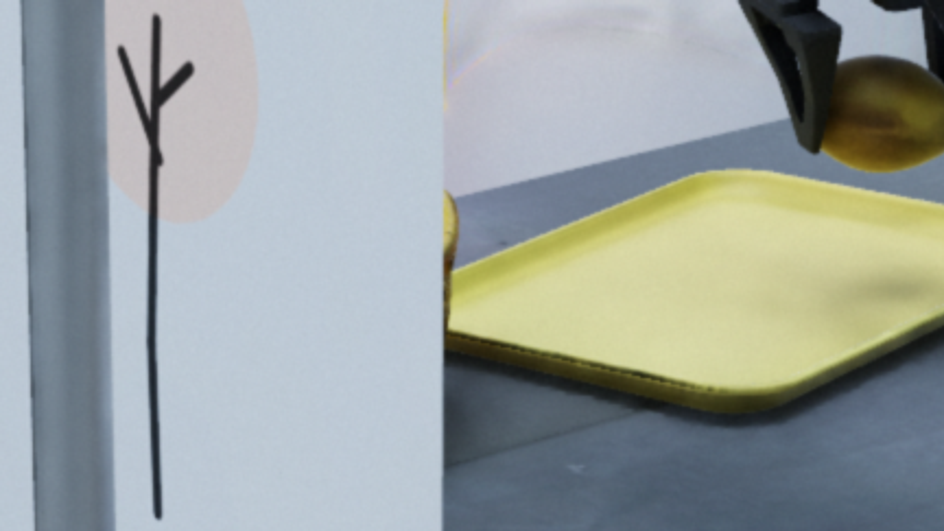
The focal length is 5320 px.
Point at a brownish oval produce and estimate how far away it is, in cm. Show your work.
Location: (907, 130)
Opposite edges: (882, 172), (904, 59)
Size in the image = √((904 - 882)² + (172 - 59)²) = 115 px
True size ≈ 5.3 cm
Depth = focal length · true size / size in the image = 5320 · 5.3 / 115 = 245.2 cm
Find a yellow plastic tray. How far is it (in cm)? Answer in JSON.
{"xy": [704, 289], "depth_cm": 248.3}
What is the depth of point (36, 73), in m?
1.52
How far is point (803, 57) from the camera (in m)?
2.39
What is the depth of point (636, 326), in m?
2.43
